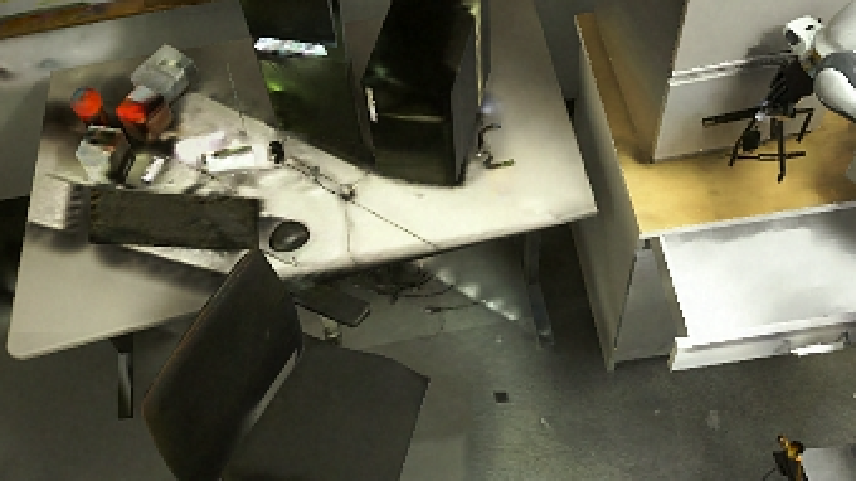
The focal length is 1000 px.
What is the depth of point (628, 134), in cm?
230.0
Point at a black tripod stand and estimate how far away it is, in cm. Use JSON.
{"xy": [751, 144], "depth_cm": 194.4}
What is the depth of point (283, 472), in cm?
236.0
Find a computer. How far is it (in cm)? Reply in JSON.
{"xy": [436, 79], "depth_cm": 218.8}
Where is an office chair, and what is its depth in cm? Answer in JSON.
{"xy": [305, 434], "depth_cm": 240.6}
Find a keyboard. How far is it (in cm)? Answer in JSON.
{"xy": [230, 222], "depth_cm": 243.3}
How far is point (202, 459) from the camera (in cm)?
225.6
